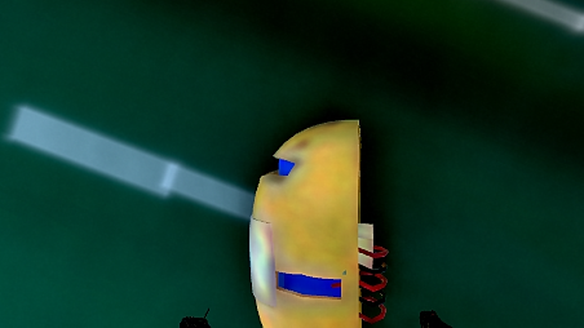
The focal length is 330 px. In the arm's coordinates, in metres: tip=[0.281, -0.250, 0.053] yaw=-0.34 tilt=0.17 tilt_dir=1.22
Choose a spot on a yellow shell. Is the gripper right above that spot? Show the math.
Yellow shell: pixel (317, 190)
Going straight down, the gripper lands at: (314, 318)
Error right in the image: about 0.001 m
Error up in the image: about 0.039 m
Image right, in the arm's axes = (cos(yaw), sin(yaw)) = (cos(-0.34), sin(-0.34)) = (0.943, -0.333)
Image up, in the arm's axes = (-sin(yaw), cos(yaw)) = (0.333, 0.943)
Move = error right * image right + error up * image up = 0.001 * (0.943, -0.333) + 0.039 * (0.333, 0.943) = (0.014, 0.036) m
Target = tip + move = (0.281, -0.250) + (0.014, 0.036) = (0.295, -0.214) m
Length of the move = sqrt(0.014^2 + 0.036^2) = 0.039 m
Lined up (within 0.02 m)? 0.039 >= 0.02, so no
